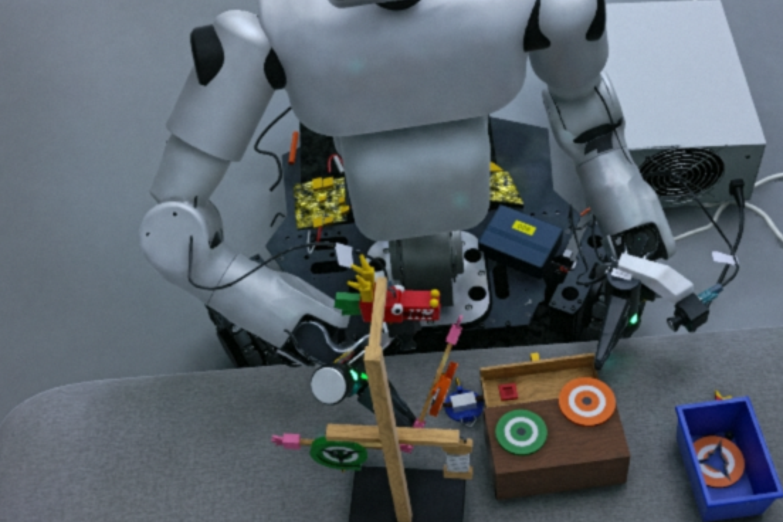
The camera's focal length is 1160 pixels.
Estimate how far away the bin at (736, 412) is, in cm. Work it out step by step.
Real size ≈ 12.7 cm
Edge pixels: (710, 401), (745, 516)
Size in pixels = sqrt((745 - 710)^2 + (516 - 401)^2) = 120 px
Depth = focal length * real size / size in pixels = 1160 * 12.7 / 120 = 122.8 cm
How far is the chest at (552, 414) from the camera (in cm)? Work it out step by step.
Real size ≈ 15.5 cm
Edge pixels: (545, 359), (563, 490)
Size in pixels = sqrt((563 - 545)^2 + (490 - 359)^2) = 132 px
Depth = focal length * real size / size in pixels = 1160 * 15.5 / 132 = 136.2 cm
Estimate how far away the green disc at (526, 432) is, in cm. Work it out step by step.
Real size ≈ 5.6 cm
Edge pixels: (495, 432), (547, 432)
Size in pixels = 547 - 495 = 52 px
Depth = focal length * real size / size in pixels = 1160 * 5.6 / 52 = 124.9 cm
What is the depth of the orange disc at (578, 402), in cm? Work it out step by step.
Real size ≈ 6.2 cm
Edge pixels: (558, 402), (615, 402)
Size in pixels = 615 - 558 = 57 px
Depth = focal length * real size / size in pixels = 1160 * 6.2 / 57 = 126.2 cm
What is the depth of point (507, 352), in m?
1.458
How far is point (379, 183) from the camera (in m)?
1.317
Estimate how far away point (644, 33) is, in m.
1.976
